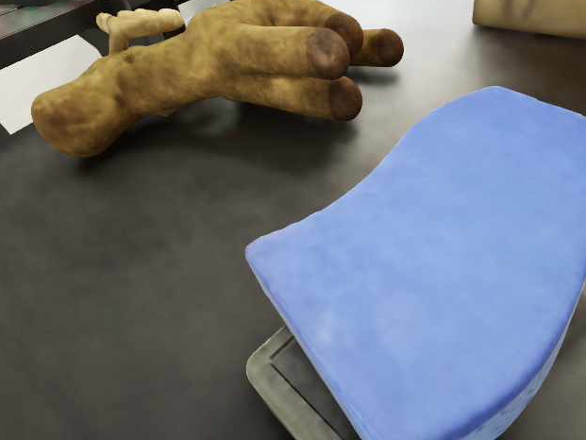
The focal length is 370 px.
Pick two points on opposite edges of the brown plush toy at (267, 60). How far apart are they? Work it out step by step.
Physical span ≈ 21.9 cm
Edge pixels: (41, 92), (402, 42)
Apparent span = √((402 − 41)² + (92 − 42)²) = 364 px
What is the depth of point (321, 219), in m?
0.106
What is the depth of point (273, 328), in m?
0.137
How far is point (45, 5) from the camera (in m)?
0.344
